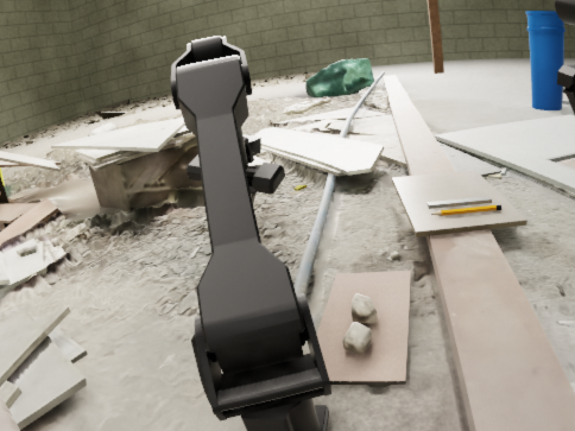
What is the Euclidean distance between the off-white tile @ [414, 204] and the long pinkish wooden plank @ [542, 407]?
A) 40.3 centimeters B) 56.5 centimeters
A
Please tell me the depth of the long pinkish wooden plank @ [542, 407] as seen from the camera.
A) 44.4 centimeters B) 25.0 centimeters
B
Depth of the off-white tile @ [414, 204] from the viewer?
A) 35.1 centimeters B) 62.0 centimeters C) 19.9 centimeters
B
For my depth test, please say which of the point at [500, 100] and the point at [227, 247] is the farther object.
A) the point at [500, 100] B) the point at [227, 247]
A
How far away does the point at [286, 139] sit from the point where this was shot?
A) 255.0 centimeters B) 127.3 centimeters C) 63.5 centimeters D) 31.7 centimeters
B
